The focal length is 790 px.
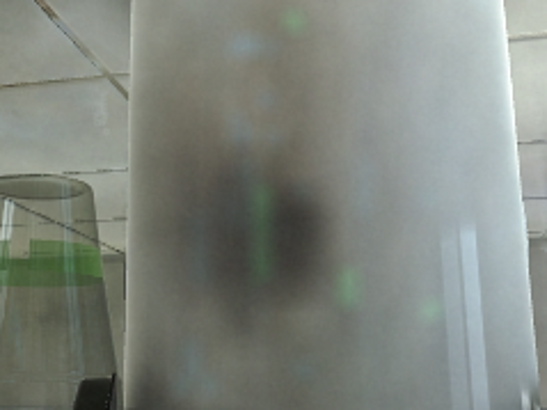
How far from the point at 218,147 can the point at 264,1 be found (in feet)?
0.091

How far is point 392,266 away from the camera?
0.442ft

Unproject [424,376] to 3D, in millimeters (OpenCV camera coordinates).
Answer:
(24, 28, 132)

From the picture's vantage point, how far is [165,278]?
14.5 centimetres

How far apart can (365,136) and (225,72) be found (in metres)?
0.028

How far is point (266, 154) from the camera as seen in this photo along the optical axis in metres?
0.139

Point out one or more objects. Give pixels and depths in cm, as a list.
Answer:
- clear plastic cup (37, 301): 33.4 cm
- white cup (397, 230): 13.6 cm

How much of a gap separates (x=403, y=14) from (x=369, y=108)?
0.019 m

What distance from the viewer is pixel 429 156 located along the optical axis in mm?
141

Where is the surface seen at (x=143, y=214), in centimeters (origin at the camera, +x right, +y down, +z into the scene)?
(-2.6, 0.2, 15.4)

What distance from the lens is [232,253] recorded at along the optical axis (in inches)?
5.41

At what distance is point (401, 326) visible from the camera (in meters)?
0.133

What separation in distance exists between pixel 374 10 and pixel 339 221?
0.127ft

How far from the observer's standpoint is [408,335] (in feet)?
0.436

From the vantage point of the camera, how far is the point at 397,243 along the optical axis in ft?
0.445
